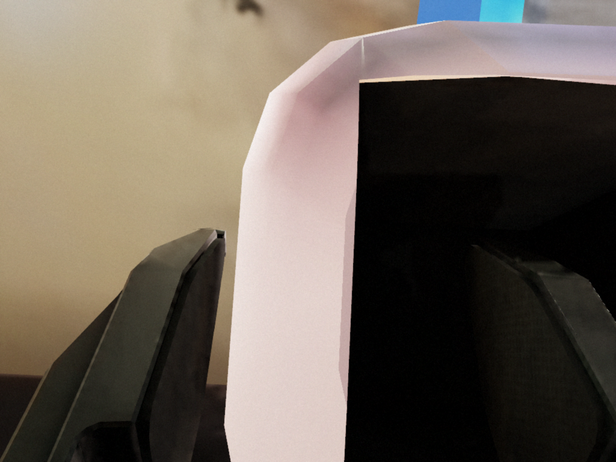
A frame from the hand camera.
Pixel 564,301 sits 2.9 inches from the camera.
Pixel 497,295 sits 3.5 inches from the camera.
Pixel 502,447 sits 3.3 inches from the camera.
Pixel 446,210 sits 7.0 inches from the camera.
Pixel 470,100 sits 3.8 inches from the camera.
